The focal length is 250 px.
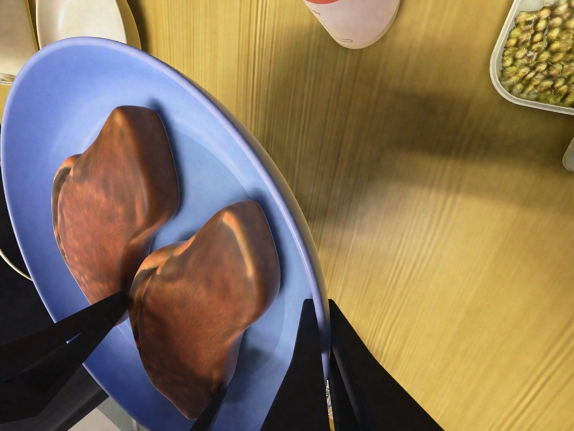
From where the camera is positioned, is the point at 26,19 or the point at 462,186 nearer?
the point at 462,186

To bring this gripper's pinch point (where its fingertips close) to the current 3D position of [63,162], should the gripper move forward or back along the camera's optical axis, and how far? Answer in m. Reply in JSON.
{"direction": "forward", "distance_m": 0.025}

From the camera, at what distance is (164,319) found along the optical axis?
0.395 ft

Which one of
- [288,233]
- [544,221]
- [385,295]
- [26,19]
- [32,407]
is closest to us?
[288,233]

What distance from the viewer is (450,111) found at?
21.3 cm

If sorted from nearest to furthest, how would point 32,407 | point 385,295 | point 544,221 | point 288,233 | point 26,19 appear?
1. point 288,233
2. point 32,407
3. point 544,221
4. point 385,295
5. point 26,19

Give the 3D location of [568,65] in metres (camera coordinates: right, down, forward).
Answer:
(0.188, -0.100, 0.164)

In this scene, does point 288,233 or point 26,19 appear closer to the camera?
point 288,233

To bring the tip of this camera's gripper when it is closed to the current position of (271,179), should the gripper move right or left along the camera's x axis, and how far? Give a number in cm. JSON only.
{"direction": "left", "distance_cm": 1.7}

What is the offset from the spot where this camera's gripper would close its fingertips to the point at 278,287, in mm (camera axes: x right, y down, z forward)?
(-16, -7, 5)

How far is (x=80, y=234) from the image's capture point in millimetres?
139

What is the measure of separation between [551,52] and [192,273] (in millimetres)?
272

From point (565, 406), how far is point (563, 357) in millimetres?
56

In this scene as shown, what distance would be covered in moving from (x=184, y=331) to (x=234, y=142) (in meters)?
0.090

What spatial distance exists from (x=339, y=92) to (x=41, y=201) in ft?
0.852

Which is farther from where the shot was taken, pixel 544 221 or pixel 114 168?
pixel 544 221

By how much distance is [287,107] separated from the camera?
275 millimetres

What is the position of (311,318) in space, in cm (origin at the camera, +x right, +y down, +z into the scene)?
(0.8, 3.4, 8.2)

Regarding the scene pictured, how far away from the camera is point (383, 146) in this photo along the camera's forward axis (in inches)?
9.59

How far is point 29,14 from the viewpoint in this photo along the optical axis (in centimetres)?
41.4

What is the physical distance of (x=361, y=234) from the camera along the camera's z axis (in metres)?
0.279

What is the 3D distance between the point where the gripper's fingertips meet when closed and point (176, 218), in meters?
0.084

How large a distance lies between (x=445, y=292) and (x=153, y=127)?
0.294 meters

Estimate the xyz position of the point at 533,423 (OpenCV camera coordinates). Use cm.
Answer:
(25.6, 21.5, 25.4)

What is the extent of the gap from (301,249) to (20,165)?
0.185m

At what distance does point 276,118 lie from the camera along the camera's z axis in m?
0.285

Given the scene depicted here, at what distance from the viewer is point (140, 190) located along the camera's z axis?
0.350 feet
